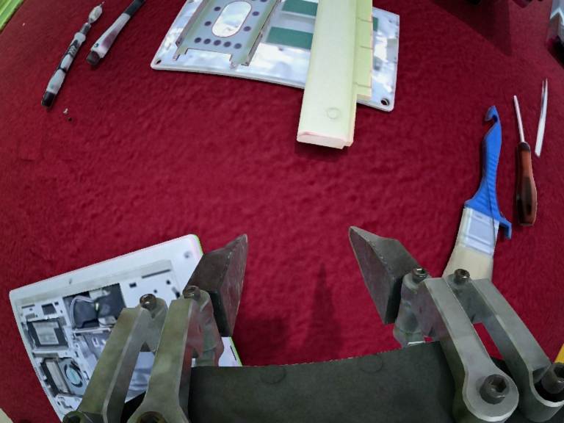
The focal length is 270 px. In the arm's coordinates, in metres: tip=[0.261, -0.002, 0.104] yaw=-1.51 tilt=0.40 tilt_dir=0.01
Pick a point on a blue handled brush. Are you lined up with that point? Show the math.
Blue handled brush: pixel (485, 209)
Where the gripper would land: (294, 233)
Error right in the image ~ 0.164 m
Error up in the image ~ 0.005 m
Image right, in the arm's axes = (cos(yaw), sin(yaw)) = (cos(-1.51), sin(-1.51)) = (0.061, -0.998)
Image up, in the arm's axes = (-sin(yaw), cos(yaw)) = (0.998, 0.061)
Move = error right * image right + error up * image up = 0.164 * (0.061, -0.998) + 0.005 * (0.998, 0.061) = (0.015, -0.163) m
New position = tip + move = (0.261, -0.002) + (0.015, -0.163) = (0.276, -0.165) m
Length of the move = sqrt(0.015**2 + (-0.163)**2) = 0.164 m
Lined up (within 0.02 m)? 0.164 >= 0.02, so no
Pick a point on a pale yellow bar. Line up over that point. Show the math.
Pale yellow bar: pixel (339, 92)
Where the gripper would land: (294, 233)
Error right in the image ~ 0.039 m
Error up in the image ~ 0.096 m
Image right, in the arm's axes = (cos(yaw), sin(yaw)) = (cos(-1.51), sin(-1.51)) = (0.061, -0.998)
Image up, in the arm's axes = (-sin(yaw), cos(yaw)) = (0.998, 0.061)
Move = error right * image right + error up * image up = 0.039 * (0.061, -0.998) + 0.096 * (0.998, 0.061) = (0.098, -0.033) m
New position = tip + move = (0.261, -0.002) + (0.098, -0.033) = (0.359, -0.035) m
Length of the move = sqrt(0.098**2 + (-0.033)**2) = 0.103 m
Already lined up (within 0.02 m)? 0.103 >= 0.02, so no
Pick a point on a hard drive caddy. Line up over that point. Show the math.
Hard drive caddy: pixel (244, 40)
Where the gripper would land: (294, 233)
Error right in the image ~ -0.029 m
Error up in the image ~ 0.166 m
Image right, in the arm's axes = (cos(yaw), sin(yaw)) = (cos(-1.51), sin(-1.51)) = (0.061, -0.998)
Image up, in the arm's axes = (-sin(yaw), cos(yaw)) = (0.998, 0.061)
Move = error right * image right + error up * image up = -0.029 * (0.061, -0.998) + 0.166 * (0.998, 0.061) = (0.164, 0.039) m
New position = tip + move = (0.261, -0.002) + (0.164, 0.039) = (0.425, 0.037) m
Length of the move = sqrt(0.164**2 + 0.039**2) = 0.169 m
Already lined up (within 0.02 m)? 0.169 >= 0.02, so no
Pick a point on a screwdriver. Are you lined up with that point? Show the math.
Screwdriver: pixel (526, 182)
Where the gripper would land: (294, 233)
Error right in the image ~ 0.224 m
Error up in the image ~ 0.026 m
Image right, in the arm's axes = (cos(yaw), sin(yaw)) = (cos(-1.51), sin(-1.51)) = (0.061, -0.998)
Image up, in the arm's axes = (-sin(yaw), cos(yaw)) = (0.998, 0.061)
Move = error right * image right + error up * image up = 0.224 * (0.061, -0.998) + 0.026 * (0.998, 0.061) = (0.040, -0.222) m
New position = tip + move = (0.261, -0.002) + (0.040, -0.222) = (0.301, -0.224) m
Length of the move = sqrt(0.040**2 + (-0.222)**2) = 0.226 m
Lined up (within 0.02 m)? 0.226 >= 0.02, so no
